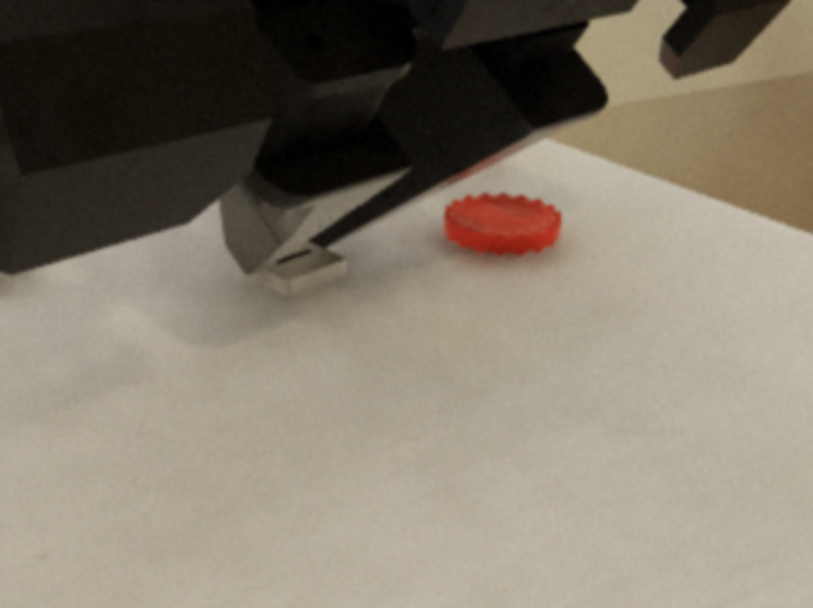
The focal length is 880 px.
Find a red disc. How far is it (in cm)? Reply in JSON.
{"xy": [480, 216], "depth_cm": 24.0}
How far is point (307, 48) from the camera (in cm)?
12.5
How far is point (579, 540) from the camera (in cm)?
14.0
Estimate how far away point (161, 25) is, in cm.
9.8
